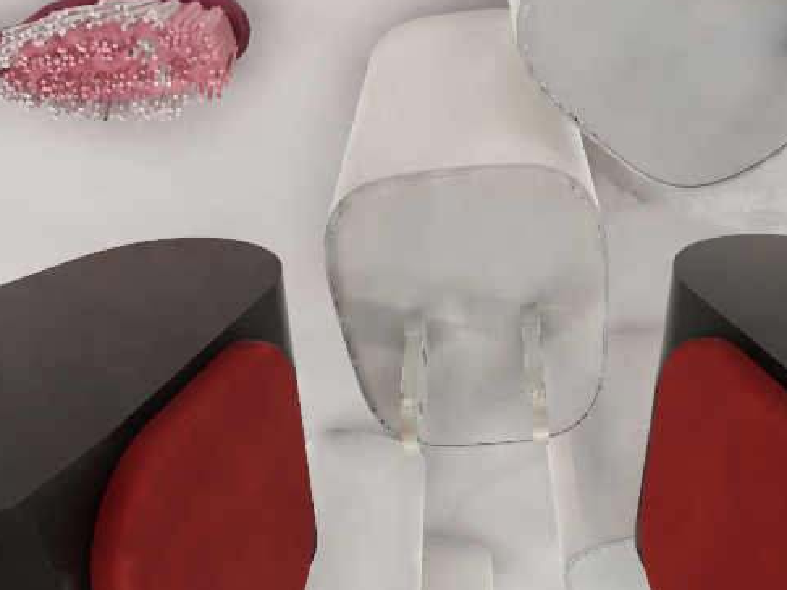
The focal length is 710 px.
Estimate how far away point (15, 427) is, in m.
0.050
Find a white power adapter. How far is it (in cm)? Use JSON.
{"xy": [451, 141], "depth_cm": 7.1}
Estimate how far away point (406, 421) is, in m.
0.068
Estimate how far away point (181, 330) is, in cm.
6.3
